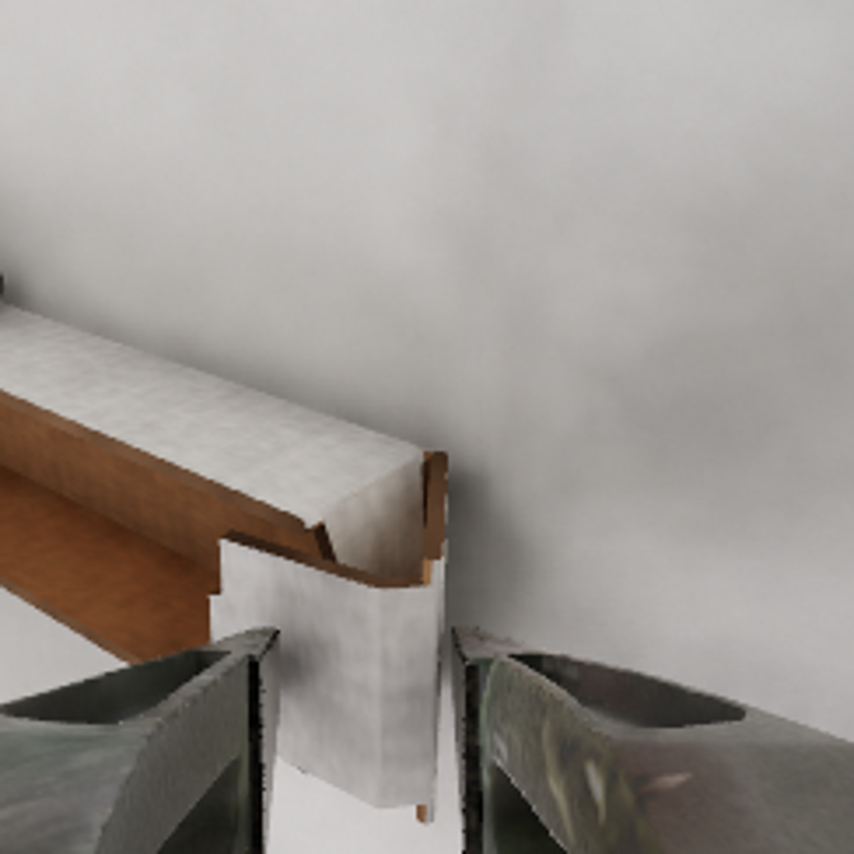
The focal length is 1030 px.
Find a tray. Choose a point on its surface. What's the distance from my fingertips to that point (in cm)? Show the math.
Where the fingertips would meet: at (362, 666), depth ~ 13.7 cm
Tray: at (12, 425), depth ~ 21.9 cm
Forward = object depth - fingertip depth = 21.9 - 13.7 = 8.2 cm
Right of the fingertips ~ -7.5 cm
Down from the fingertips ~ -2.3 cm
Total distance = sqrt(forward**2 + right**2 + down**2) = sqrt(8.2**2 + (-7.5)**2 + (-2.3)**2) = 11.3 cm
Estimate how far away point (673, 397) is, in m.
0.126
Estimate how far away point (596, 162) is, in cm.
12.4
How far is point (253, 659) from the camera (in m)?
0.114
